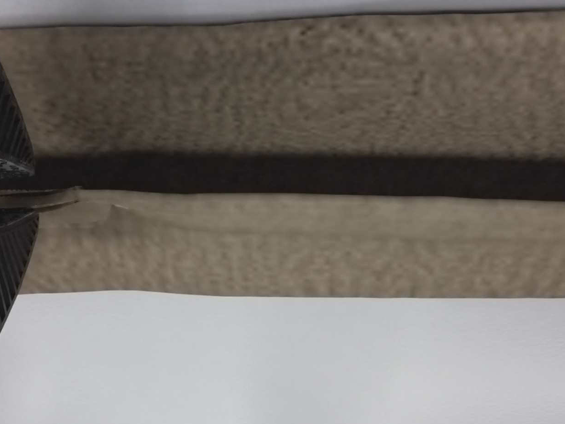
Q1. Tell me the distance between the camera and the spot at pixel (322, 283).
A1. approx. 20.8 cm

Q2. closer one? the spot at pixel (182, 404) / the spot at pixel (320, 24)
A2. the spot at pixel (320, 24)

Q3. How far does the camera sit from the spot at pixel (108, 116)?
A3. approx. 21.1 cm

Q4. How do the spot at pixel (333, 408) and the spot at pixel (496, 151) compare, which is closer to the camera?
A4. the spot at pixel (496, 151)

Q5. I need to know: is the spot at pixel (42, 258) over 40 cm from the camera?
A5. no

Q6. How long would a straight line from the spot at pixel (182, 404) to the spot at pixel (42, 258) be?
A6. approx. 22.4 cm

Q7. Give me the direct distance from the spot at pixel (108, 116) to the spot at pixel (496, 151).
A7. approx. 12.1 cm

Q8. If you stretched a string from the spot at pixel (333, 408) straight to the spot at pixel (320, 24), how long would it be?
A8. approx. 27.5 cm

